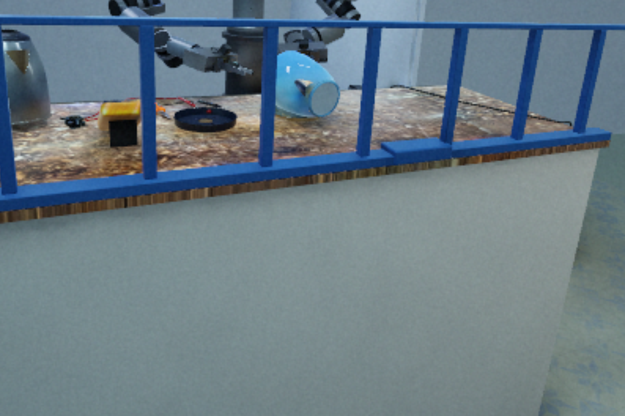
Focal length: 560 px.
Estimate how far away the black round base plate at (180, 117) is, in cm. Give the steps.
Actual size ~ 16.3 cm
Edge pixels: (173, 119), (236, 119)
Size in pixels = 236 - 173 = 63 px
Depth = focal length * actual size / size in pixels = 560 * 16.3 / 63 = 144.9 cm
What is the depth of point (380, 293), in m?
1.318
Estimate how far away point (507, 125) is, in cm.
158.0
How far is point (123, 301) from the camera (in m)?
1.036
